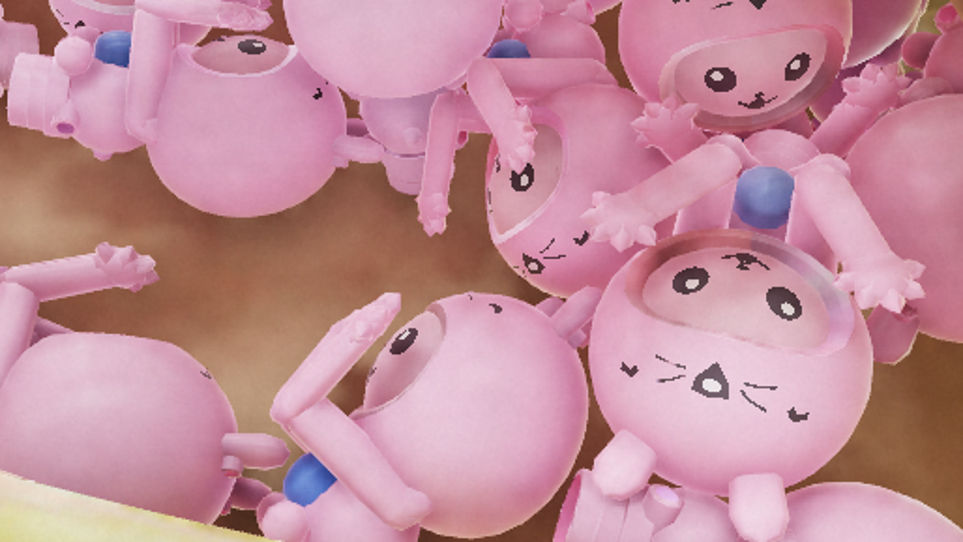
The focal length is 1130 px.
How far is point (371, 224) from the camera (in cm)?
34.3
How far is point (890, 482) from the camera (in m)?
0.297
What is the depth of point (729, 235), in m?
0.250
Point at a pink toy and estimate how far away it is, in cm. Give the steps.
Position in the image: (265, 137)
Endpoints: (136, 11), (236, 217)
Apparent size = sqrt((236 - 136)**2 + (217 - 11)**2) = 229 px
Physical size ~ 6.2 cm
Depth = focal length * physical size / apparent size = 1130 * 6.2 / 229 = 30.6 cm
